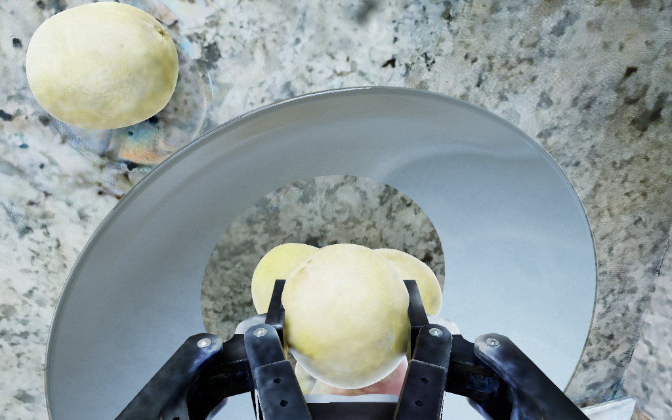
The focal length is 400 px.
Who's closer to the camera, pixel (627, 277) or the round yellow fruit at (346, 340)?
round yellow fruit at (346, 340)
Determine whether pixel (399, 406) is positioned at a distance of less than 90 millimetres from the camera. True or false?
false
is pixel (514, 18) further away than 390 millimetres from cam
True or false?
false
